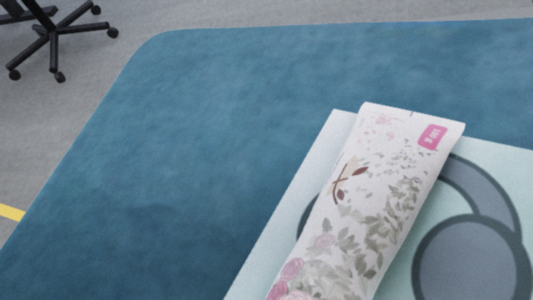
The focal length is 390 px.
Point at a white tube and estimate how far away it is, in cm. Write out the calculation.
Pixel: (357, 232)
Edge pixels: (321, 189), (407, 233)
Span in pixels = √((407 − 321)² + (233 − 189)²) = 97 px
Physical span ≈ 4.2 cm
Distance from the camera = focal length × physical span / span in pixels = 390 × 4.2 / 97 = 16.9 cm
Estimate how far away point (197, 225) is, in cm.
32.7
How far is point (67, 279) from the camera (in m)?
0.331
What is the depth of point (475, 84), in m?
0.332
